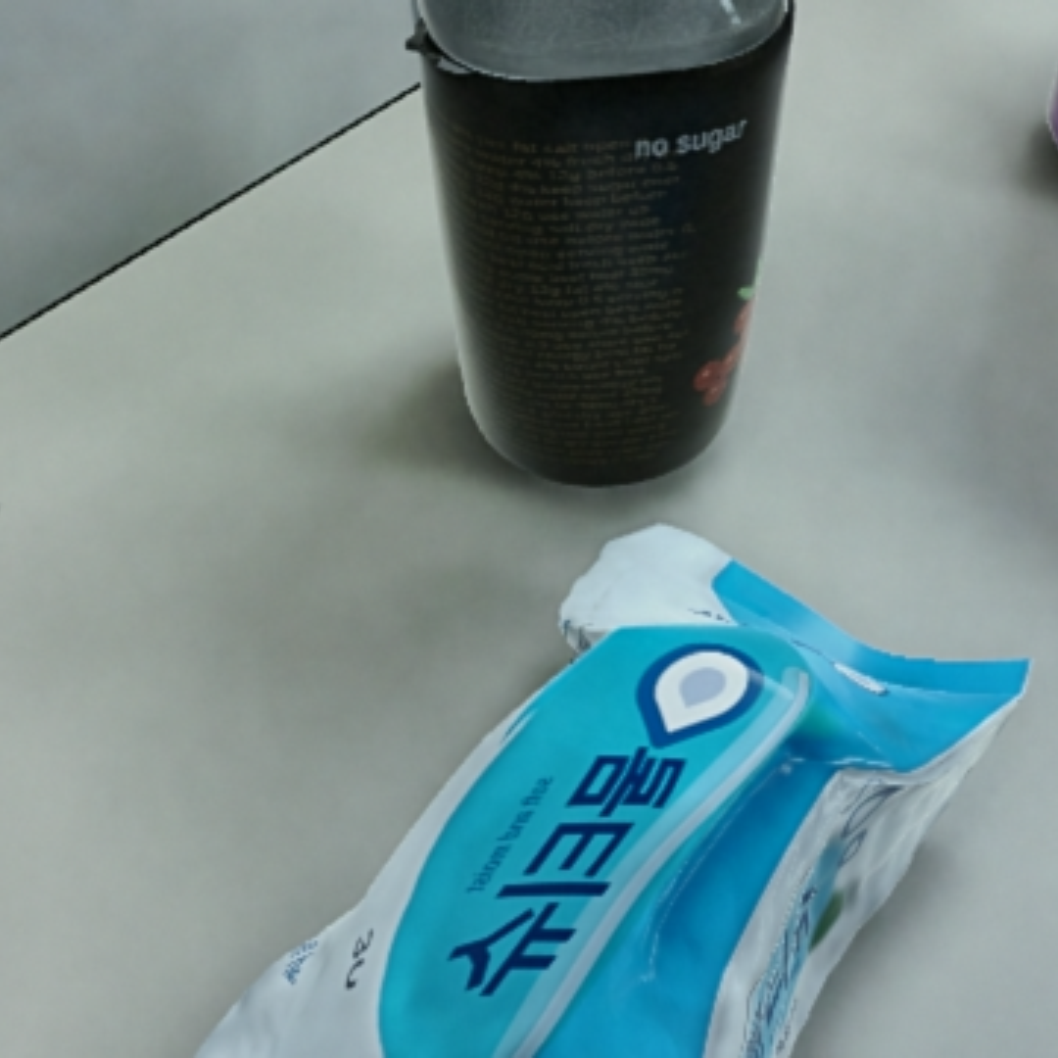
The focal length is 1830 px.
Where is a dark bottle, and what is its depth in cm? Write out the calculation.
Location: (601, 265)
Edges: (440, 243), (767, 243)
Size in pixels = 767 - 440 = 327 px
Real size: about 6.2 cm
Distance from the camera = focal length * real size / size in pixels = 1830 * 6.2 / 327 = 34.7 cm
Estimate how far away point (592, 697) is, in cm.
29.3
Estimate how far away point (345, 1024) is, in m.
0.288
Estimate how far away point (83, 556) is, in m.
0.388
